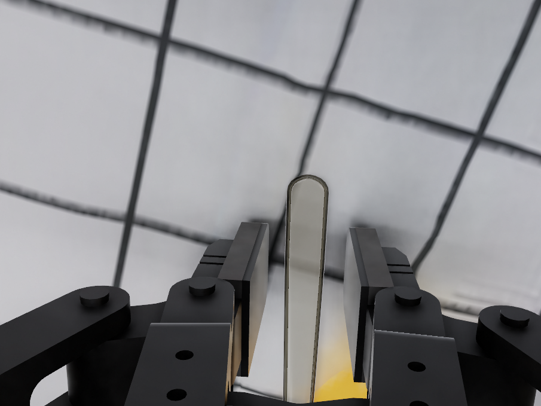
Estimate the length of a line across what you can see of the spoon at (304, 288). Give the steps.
True size ≈ 1.0 cm
Endpoints: (284, 287), (322, 290)
Size in pixels = √((322 - 284)² + (290 - 287)²) = 38 px
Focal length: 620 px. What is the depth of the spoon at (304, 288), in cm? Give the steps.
Distance from the camera = focal length · true size / size in pixels = 620 · 1.0 / 38 = 16.3 cm
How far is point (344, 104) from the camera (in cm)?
14.4
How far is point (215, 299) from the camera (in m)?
0.11
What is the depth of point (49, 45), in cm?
13.9
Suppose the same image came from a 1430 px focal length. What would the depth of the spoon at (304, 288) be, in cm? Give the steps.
Distance from the camera = focal length · true size / size in pixels = 1430 · 1.0 / 38 = 37.6 cm
